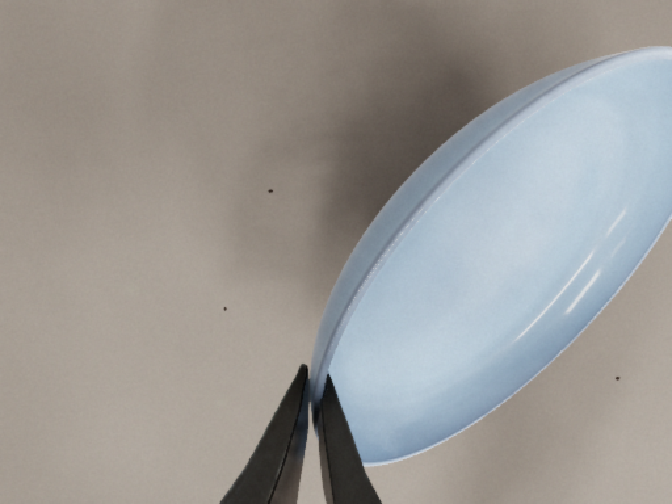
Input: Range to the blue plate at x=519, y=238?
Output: 157 mm
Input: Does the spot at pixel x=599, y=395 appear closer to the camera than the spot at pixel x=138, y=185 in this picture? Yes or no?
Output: no
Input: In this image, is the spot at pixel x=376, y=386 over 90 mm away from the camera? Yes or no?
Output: yes
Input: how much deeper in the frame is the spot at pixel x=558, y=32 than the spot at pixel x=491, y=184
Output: 106 mm
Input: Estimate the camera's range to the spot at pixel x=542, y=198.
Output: 148 mm
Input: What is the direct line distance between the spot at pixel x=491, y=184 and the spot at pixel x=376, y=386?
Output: 109 mm
